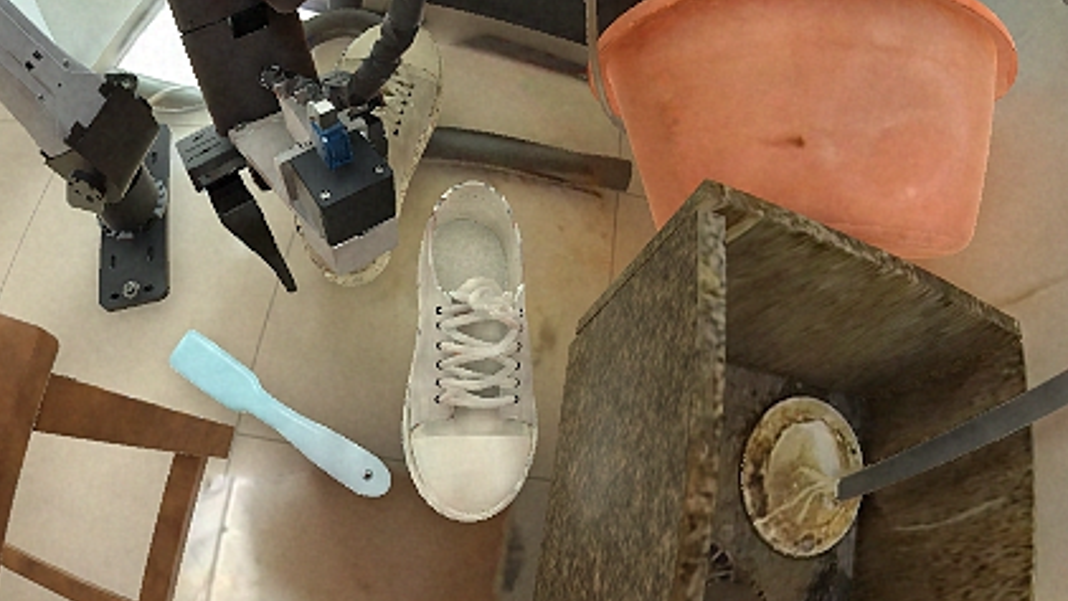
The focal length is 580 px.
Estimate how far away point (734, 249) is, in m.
0.338
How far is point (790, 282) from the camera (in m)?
0.357
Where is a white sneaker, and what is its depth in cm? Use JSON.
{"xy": [465, 356], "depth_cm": 39.8}
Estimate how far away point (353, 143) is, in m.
0.197
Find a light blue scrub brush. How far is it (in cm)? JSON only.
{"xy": [221, 379], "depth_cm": 42.4}
